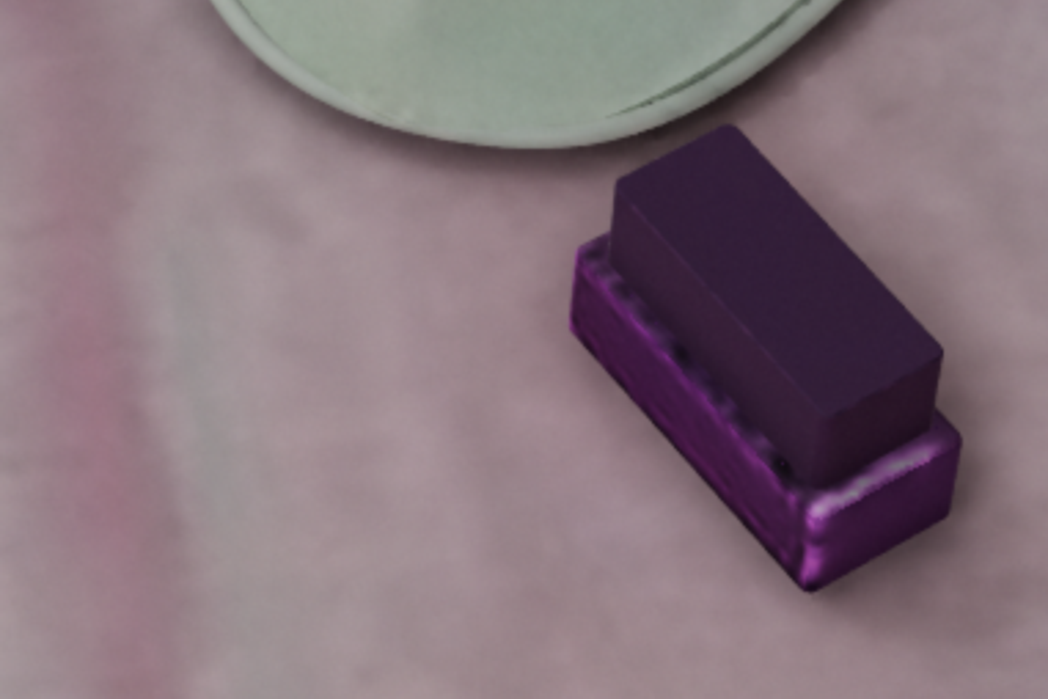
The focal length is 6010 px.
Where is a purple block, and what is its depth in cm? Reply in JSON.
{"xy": [724, 350], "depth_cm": 93.7}
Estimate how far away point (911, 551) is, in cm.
95.3
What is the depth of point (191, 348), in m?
0.965
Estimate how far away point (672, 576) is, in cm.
94.5
